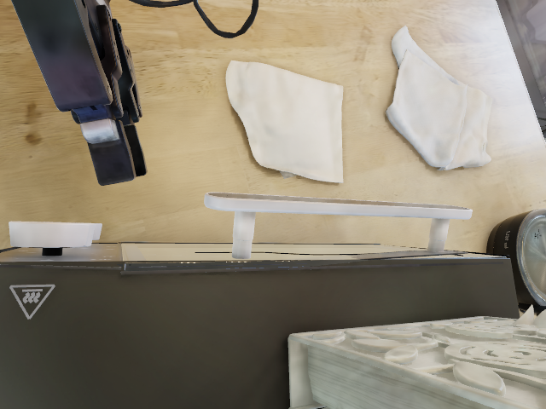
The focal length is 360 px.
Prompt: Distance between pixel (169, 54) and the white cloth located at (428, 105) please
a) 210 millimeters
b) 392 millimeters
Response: b

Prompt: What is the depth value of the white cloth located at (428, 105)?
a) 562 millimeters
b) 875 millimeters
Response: a

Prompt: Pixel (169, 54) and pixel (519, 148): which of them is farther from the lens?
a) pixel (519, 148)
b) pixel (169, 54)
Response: a

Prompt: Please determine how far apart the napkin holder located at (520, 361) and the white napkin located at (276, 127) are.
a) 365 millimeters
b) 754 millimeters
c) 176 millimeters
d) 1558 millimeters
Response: a

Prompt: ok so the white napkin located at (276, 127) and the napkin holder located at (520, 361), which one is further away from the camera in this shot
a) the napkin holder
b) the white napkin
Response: b

